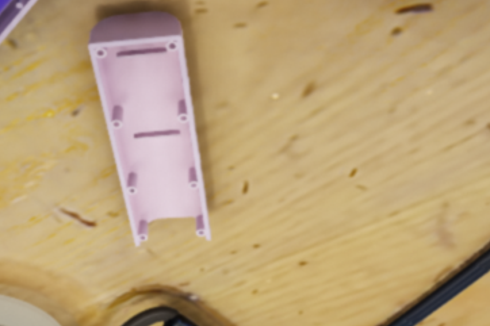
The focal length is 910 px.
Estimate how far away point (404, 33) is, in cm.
23.5
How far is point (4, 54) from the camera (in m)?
0.24
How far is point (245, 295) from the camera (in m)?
0.31
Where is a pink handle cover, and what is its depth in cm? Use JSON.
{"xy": [175, 183], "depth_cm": 27.1}
